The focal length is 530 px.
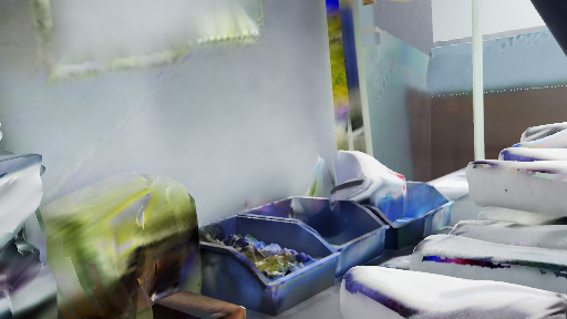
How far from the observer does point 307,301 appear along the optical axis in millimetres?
617

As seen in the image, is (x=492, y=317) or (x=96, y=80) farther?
(x=96, y=80)

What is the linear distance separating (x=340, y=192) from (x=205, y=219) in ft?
0.690

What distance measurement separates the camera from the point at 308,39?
909 mm

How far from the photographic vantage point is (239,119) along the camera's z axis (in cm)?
79.1

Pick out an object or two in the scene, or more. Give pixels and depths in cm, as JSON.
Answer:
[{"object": "wrapped packet", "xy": [542, 237], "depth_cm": 57.7}, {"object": "blue bin", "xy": [367, 242], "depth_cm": 72.9}, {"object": "wooden block", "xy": [192, 316], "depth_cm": 51.6}]

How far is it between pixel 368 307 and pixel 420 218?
34.2 centimetres

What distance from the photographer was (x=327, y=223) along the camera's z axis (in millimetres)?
828

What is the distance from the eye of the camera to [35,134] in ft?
1.852

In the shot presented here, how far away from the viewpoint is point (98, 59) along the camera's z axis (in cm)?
61.9

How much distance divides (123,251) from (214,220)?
7.46 inches

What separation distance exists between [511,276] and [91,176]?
466 mm

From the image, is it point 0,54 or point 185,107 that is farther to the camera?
point 185,107

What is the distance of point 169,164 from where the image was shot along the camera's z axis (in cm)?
69.7

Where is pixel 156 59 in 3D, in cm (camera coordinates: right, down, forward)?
(-16.3, -12.8, 68.1)

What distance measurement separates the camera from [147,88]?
67.1 cm

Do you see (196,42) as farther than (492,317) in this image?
Yes

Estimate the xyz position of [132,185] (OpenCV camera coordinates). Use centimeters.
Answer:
(-16.4, 2.8, 57.0)
